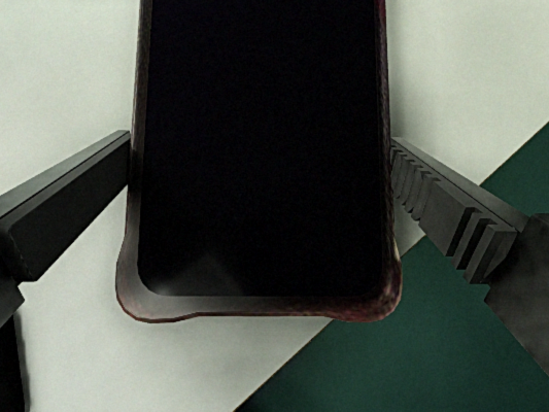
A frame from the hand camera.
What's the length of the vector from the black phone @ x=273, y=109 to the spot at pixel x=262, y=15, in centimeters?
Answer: 3.1 centimeters
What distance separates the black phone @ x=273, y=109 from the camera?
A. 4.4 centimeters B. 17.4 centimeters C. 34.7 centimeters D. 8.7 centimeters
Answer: D
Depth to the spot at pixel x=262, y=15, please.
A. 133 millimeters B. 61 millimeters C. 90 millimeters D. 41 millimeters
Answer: C
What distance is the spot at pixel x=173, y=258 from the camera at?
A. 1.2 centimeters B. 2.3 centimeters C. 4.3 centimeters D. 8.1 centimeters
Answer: D
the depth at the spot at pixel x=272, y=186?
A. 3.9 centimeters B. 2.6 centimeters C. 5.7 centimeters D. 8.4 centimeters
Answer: D
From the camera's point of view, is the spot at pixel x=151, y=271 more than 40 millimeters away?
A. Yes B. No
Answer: A
